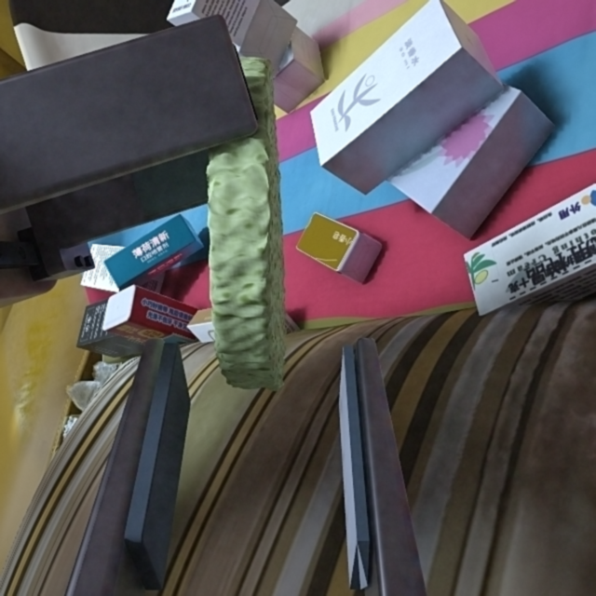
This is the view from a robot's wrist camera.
Estimate the straight-line distance from the gripper tips to the white box at 361,113. (Unit: m) Roughly is fine. Format: JSON
Answer: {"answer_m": 0.19}
Could you work out how far sideways the hand needs to shift to line up with the small mustard-yellow pack at 356,265? (Unit: m) Roughly is fine. Format: JSON Use signs: + is right.
Answer: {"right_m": 0.04}
Estimate the left/right move needed to align the gripper with the teal box at 181,246. (Unit: m) Roughly is fine. Format: JSON Positive means right.
Answer: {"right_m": -0.08}
How far are the fingers' ends from the small cube box at 307,75? (Unit: m) Roughly is fine. Format: JSON
Answer: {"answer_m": 0.35}
Camera view: point 502,154 left or right of the gripper? Format: JSON
Answer: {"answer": "right"}
Would the gripper still be short of the small mustard-yellow pack at 356,265 after advancing 0.08 m in the direction it points? Format: JSON
Answer: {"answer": true}
Is point 450,521 leftward or rightward of the gripper? Format: JSON
Answer: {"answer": "right"}
